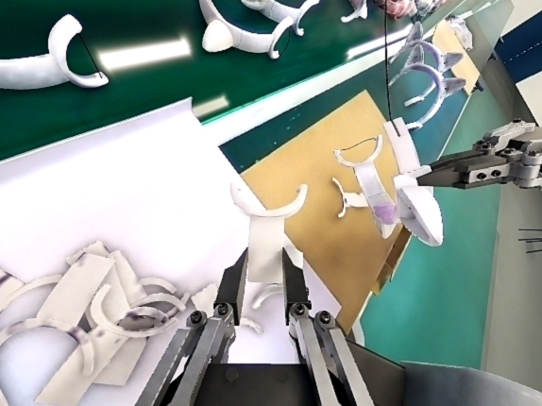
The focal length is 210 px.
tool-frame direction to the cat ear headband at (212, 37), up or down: up
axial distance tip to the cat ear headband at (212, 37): 25.5 centimetres
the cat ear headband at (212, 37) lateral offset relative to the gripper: left by 8.6 centimetres
